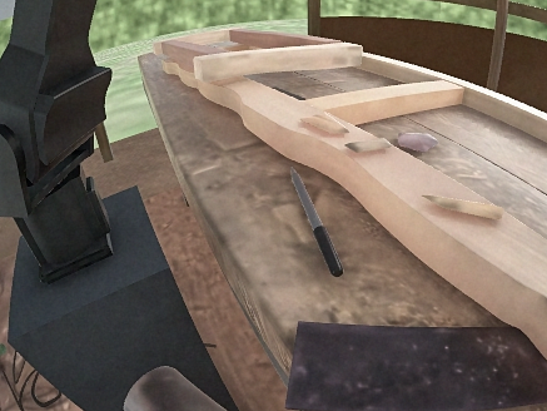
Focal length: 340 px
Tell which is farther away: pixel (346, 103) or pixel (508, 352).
pixel (346, 103)
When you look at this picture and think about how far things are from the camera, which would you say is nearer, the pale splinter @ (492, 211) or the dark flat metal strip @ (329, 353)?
the dark flat metal strip
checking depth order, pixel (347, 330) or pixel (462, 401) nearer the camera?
pixel (462, 401)
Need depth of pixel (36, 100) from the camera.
0.144 m
